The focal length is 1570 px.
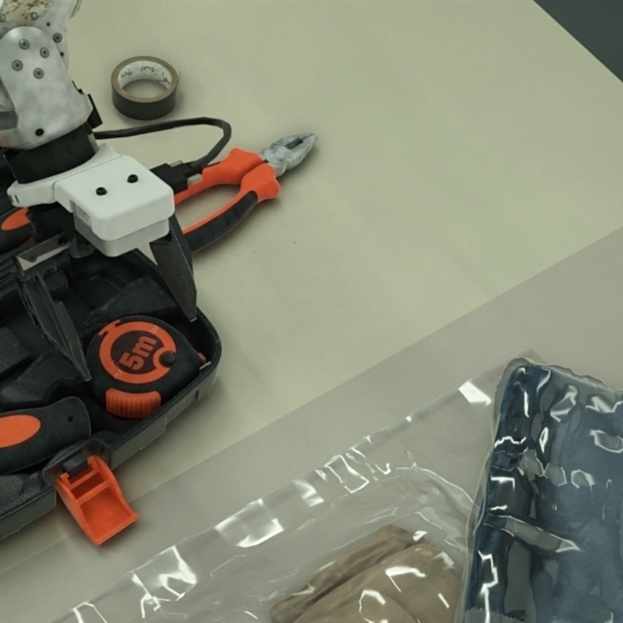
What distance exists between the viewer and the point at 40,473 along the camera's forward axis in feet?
2.924

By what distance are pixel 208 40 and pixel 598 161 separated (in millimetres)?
299

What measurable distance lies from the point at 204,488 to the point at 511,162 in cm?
34.5

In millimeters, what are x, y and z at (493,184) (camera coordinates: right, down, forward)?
(127, -89, 1094)

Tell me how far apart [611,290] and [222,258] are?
0.850 ft

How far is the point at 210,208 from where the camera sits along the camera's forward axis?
41.66 inches

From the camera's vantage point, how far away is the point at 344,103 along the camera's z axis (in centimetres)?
112.9

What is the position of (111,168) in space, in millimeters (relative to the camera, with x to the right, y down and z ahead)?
(-109, -78, 853)

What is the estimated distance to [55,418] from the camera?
909 millimetres

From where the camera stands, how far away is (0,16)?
2.785 ft

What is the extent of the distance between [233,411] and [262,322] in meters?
0.071

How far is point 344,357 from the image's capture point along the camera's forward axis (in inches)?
39.05

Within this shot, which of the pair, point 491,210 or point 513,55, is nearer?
point 491,210

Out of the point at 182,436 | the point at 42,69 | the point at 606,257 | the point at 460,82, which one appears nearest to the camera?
the point at 42,69

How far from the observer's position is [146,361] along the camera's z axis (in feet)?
3.077

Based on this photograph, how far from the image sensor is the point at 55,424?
35.70 inches

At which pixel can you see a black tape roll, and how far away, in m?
(150, 113), 1.097 m

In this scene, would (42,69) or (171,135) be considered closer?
(42,69)
